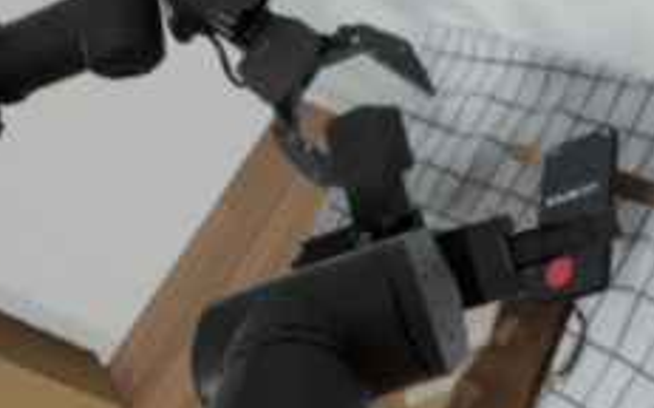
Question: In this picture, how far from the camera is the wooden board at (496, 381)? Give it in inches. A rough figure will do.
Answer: roughly 32 inches

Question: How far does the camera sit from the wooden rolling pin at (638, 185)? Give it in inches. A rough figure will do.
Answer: roughly 31 inches

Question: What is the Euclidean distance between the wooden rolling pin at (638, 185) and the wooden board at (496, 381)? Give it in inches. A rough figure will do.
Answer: roughly 8 inches

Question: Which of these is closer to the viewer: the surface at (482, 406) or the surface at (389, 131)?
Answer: the surface at (389, 131)

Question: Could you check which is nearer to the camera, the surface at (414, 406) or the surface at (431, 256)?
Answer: the surface at (431, 256)

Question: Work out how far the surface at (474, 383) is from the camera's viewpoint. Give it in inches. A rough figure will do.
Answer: roughly 33 inches

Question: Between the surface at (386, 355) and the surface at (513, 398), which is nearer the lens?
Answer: the surface at (386, 355)

